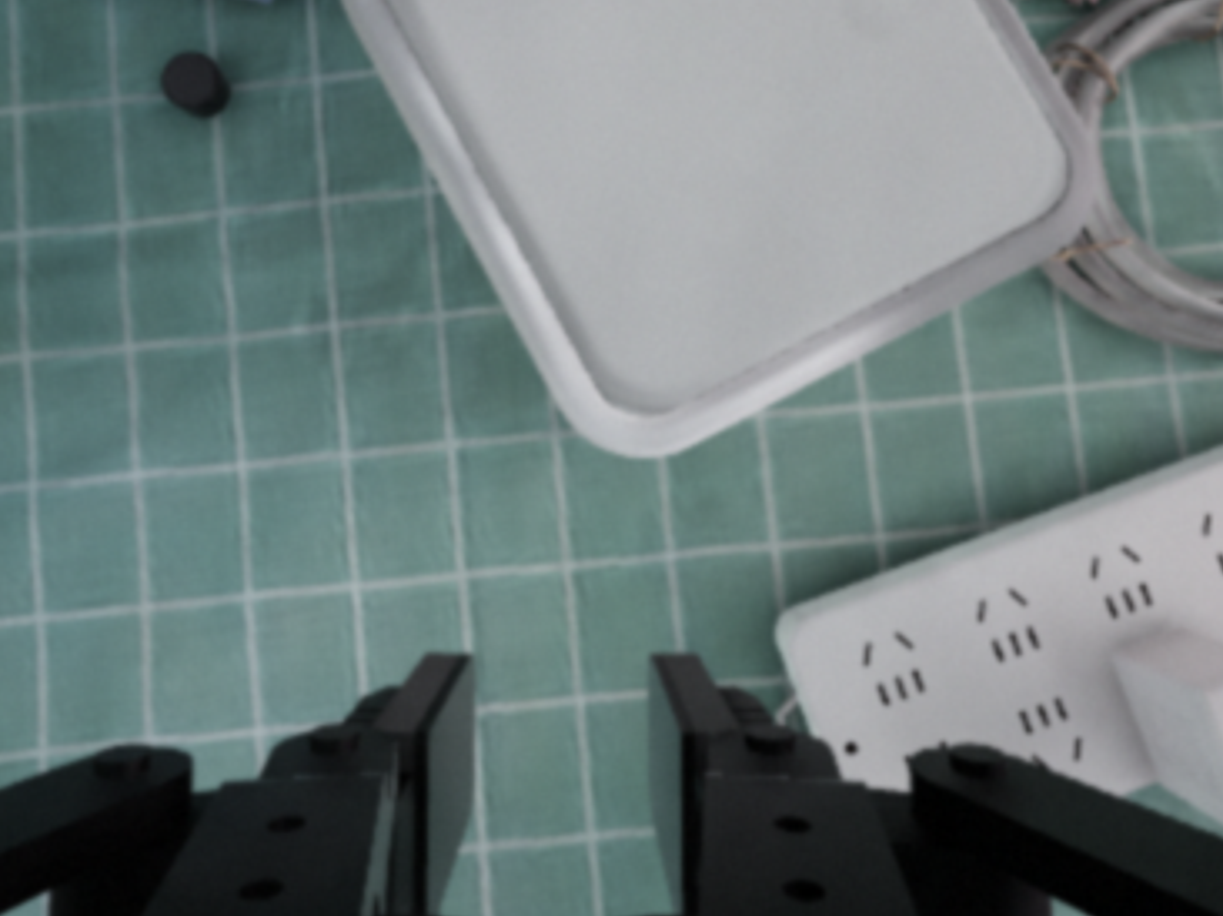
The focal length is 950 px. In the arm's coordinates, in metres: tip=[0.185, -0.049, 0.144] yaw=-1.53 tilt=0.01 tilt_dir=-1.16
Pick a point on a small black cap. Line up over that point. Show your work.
Small black cap: at (208, 98)
Going straight down, the gripper lands at: (566, 537)
Offset right in the image: about -0.132 m
Offset up in the image: about 0.161 m
Image right, in the arm's axes = (cos(yaw), sin(yaw)) = (cos(-1.53), sin(-1.53)) = (0.041, -0.999)
Image up, in the arm's axes = (-sin(yaw), cos(yaw)) = (0.999, 0.041)
Move = offset right * image right + offset up * image up = -0.132 * (0.041, -0.999) + 0.161 * (0.999, 0.041) = (0.155, 0.138) m
New position = tip + move = (0.185, -0.049) + (0.155, 0.138) = (0.340, 0.089) m
Distance to move = sqrt(0.155^2 + 0.138^2) = 0.208 m
Already lined up (within 0.02 m)? 0.208 >= 0.02, so no
